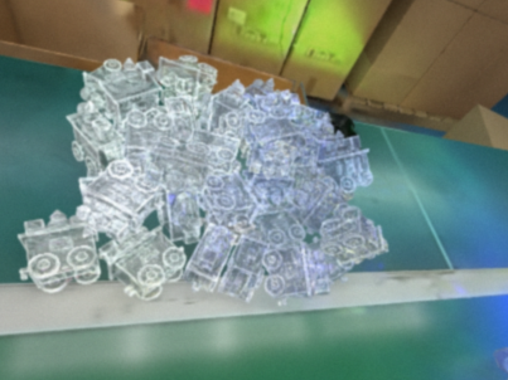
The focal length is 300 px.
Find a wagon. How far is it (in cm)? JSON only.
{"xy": [101, 146], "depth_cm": 29.9}
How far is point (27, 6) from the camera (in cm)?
98.5
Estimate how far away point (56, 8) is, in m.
0.996
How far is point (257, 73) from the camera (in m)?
1.167
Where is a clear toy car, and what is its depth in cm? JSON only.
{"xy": [209, 263], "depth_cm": 25.8}
